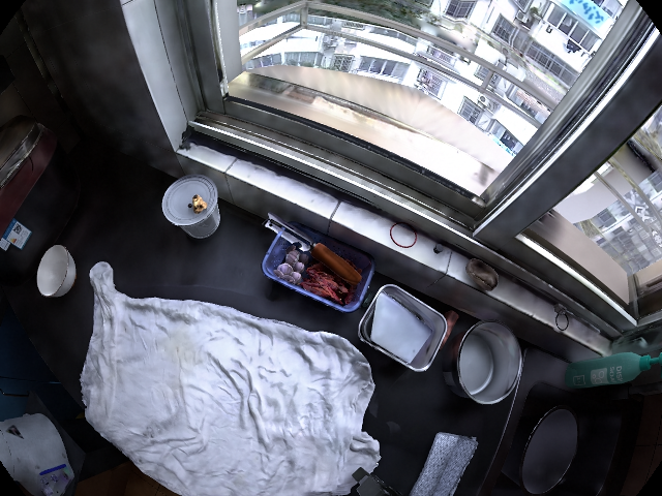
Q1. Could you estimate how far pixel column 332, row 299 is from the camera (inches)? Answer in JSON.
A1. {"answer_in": 16.7}

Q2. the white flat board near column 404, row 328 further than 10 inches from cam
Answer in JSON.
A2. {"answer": true}

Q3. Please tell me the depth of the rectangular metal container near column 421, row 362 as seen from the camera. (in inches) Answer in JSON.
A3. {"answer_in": 15.0}

